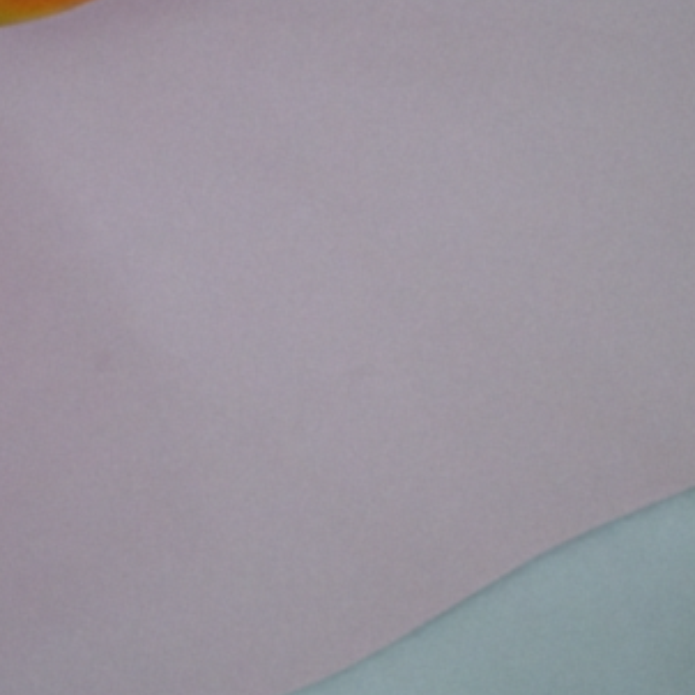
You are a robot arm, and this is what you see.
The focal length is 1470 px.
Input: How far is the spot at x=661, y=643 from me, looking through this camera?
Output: 0.222m.
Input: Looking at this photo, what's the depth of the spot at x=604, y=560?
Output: 0.231m.
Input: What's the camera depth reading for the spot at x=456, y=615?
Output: 0.231m.
